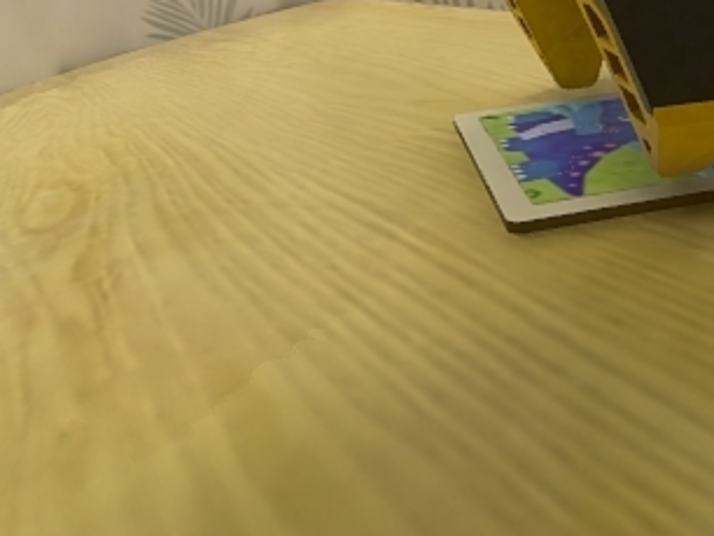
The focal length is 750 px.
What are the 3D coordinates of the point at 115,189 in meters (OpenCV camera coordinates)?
(-0.100, -0.032, 0.298)

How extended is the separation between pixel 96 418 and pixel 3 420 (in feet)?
0.089

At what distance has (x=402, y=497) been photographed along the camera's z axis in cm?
11.8

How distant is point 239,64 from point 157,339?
36.1 centimetres

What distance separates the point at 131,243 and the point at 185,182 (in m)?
0.052

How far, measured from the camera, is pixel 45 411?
16.1 centimetres

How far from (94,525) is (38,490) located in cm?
2.0

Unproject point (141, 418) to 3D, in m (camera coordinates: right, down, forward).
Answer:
(-0.046, 0.031, 0.152)

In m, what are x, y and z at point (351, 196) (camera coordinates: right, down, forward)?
(-0.002, -0.023, 0.240)

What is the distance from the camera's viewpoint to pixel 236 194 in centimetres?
26.2

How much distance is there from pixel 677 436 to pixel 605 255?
0.068 meters

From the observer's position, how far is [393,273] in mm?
188

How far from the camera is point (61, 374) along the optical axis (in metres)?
0.175

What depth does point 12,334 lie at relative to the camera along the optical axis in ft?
0.654

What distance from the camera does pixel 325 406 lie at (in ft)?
0.473

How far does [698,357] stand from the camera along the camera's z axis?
0.133 meters

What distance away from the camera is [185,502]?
0.127 metres

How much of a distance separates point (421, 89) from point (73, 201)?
167 millimetres
